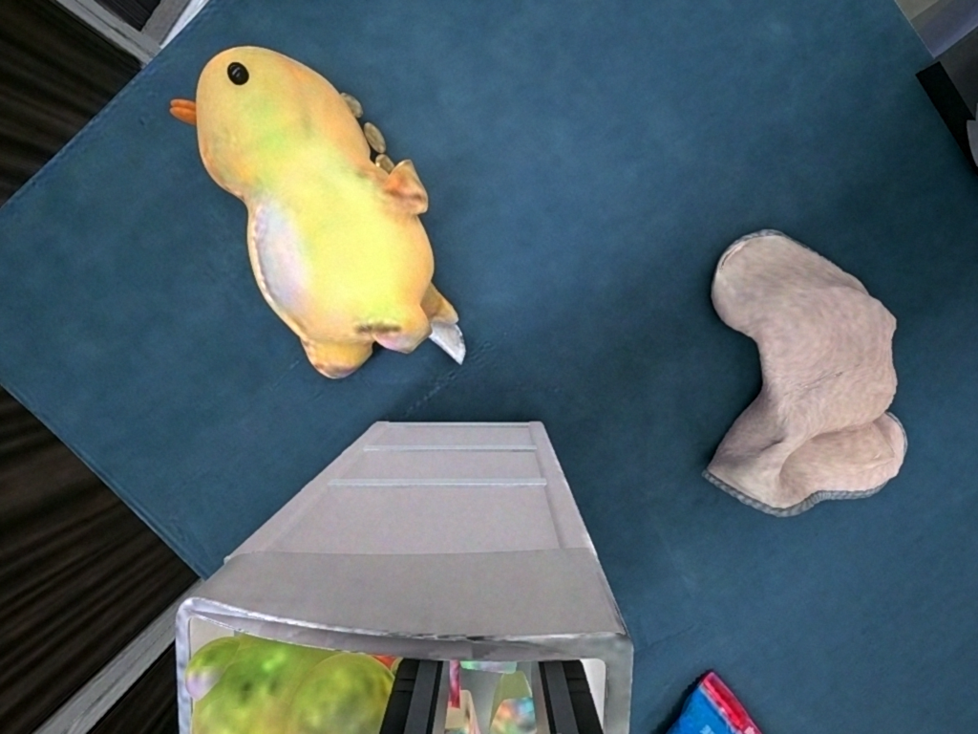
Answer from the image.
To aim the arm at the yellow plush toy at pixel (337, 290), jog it four inches left and five inches up.
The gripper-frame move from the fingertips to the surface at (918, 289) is thirteen inches right, five inches up and nine inches forward.
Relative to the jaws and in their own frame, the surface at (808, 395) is eight inches right, two inches up and seven inches forward.
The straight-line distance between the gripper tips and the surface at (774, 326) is twelve inches.
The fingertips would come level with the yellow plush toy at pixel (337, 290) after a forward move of six inches.
